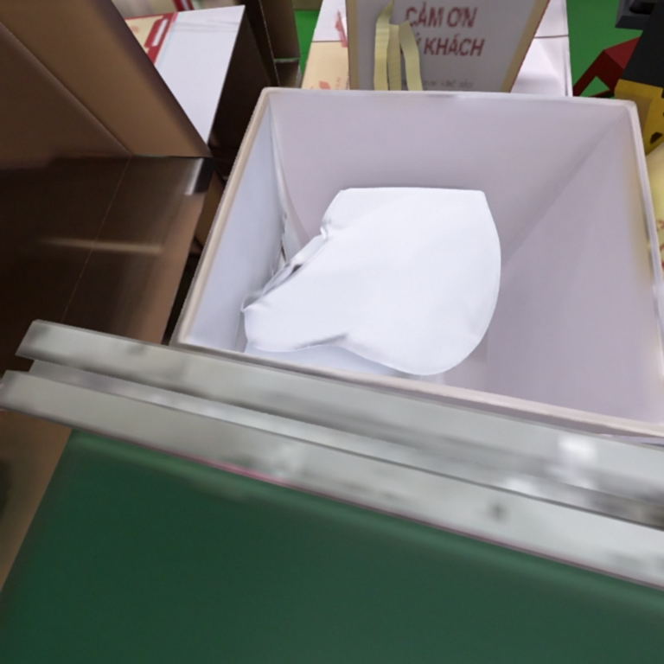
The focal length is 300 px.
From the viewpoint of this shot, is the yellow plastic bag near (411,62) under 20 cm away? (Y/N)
N
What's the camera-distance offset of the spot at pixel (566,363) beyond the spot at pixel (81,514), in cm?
roughly 4.7 cm
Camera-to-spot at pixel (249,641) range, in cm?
roughly 9.8 cm
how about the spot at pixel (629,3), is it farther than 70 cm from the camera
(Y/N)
N
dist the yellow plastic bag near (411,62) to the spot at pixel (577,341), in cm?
roughly 31.4 cm
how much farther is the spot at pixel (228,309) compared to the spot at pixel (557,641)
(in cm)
roughly 8.3 cm
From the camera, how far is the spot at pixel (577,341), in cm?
roughly 15.7 cm
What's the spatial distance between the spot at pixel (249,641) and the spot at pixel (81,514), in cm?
roughly 7.9 cm
